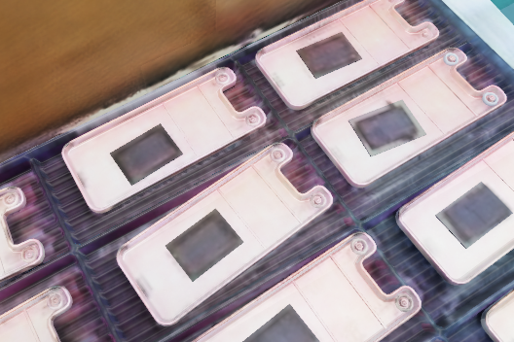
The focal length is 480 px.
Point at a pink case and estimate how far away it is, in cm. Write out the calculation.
Position in the image: (476, 205)
Endpoints: (452, 173), (506, 253)
Span in the image = sqrt((506 - 452)**2 + (253 - 173)**2) = 97 px
True span ~ 4.4 cm
Distance from the camera = focal length * true span / span in the image = 480 * 4.4 / 97 = 21.8 cm
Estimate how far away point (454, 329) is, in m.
0.216
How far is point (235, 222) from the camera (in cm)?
23.5
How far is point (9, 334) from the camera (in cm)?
21.4
